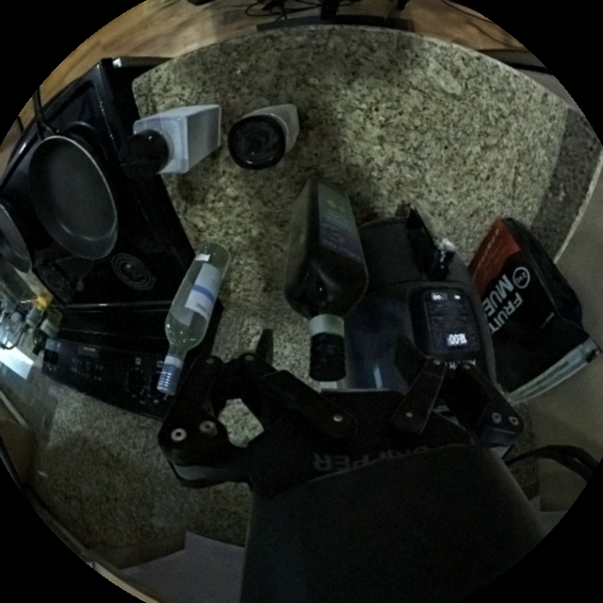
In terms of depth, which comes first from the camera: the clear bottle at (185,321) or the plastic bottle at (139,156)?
The plastic bottle is the nearer one.
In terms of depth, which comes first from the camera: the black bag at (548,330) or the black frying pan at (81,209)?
The black bag is the nearer one.
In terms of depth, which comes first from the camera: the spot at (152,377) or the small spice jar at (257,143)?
The small spice jar at (257,143) is the nearer one.
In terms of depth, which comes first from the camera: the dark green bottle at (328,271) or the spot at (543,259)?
The dark green bottle at (328,271) is the nearer one.
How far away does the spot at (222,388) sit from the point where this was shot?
Somewhere near 0.102 m.
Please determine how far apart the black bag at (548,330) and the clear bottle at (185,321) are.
The distance is about 0.608 m.
